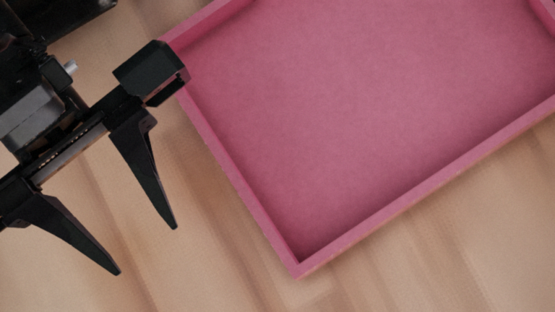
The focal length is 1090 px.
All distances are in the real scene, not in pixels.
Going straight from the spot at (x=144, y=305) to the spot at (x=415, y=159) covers 25 centimeters.
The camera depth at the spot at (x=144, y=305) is 87 centimeters.
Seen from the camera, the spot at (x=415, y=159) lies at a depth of 86 centimeters.
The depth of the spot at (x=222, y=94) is 88 centimeters.
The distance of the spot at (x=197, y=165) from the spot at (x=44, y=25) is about 17 centimeters.
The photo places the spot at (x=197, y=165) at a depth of 88 centimeters.
